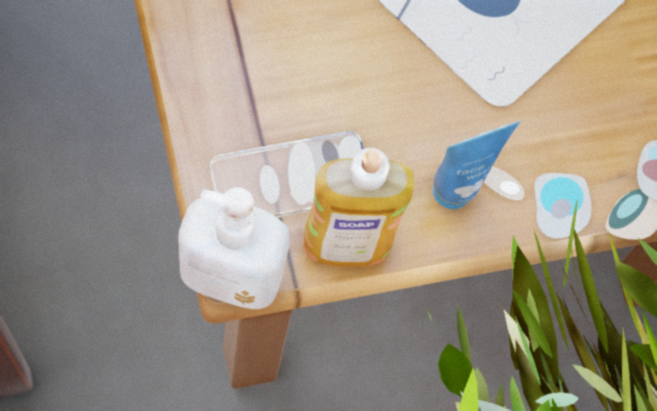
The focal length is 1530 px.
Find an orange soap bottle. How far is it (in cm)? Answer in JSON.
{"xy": [334, 223], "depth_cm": 131.4}
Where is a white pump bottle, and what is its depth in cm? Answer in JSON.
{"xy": [245, 279], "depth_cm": 130.8}
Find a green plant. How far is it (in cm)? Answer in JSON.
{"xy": [630, 375], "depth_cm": 120.6}
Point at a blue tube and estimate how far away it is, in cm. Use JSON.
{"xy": [457, 186], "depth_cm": 139.1}
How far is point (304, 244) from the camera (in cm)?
142.0
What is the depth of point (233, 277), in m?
1.313
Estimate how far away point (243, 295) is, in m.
1.356
